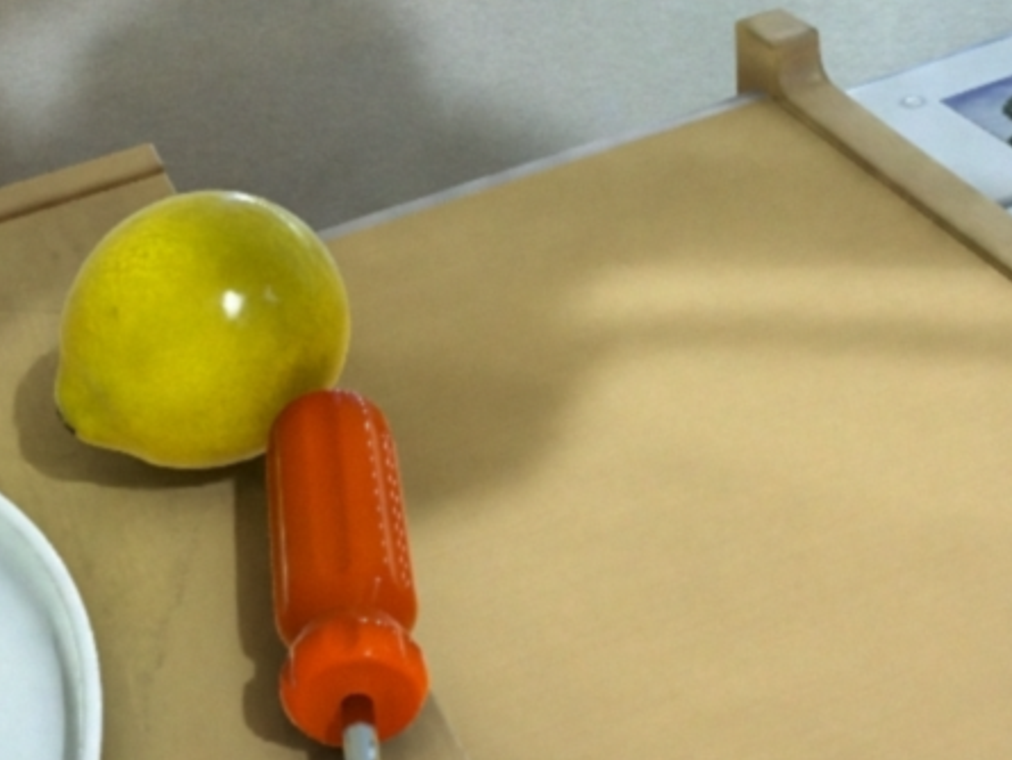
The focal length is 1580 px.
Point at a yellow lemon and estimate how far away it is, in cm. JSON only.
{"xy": [219, 333], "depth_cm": 36.1}
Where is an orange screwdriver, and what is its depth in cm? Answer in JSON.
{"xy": [367, 556], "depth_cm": 32.4}
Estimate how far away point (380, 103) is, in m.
0.674
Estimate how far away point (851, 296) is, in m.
0.476
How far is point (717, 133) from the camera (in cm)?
56.6
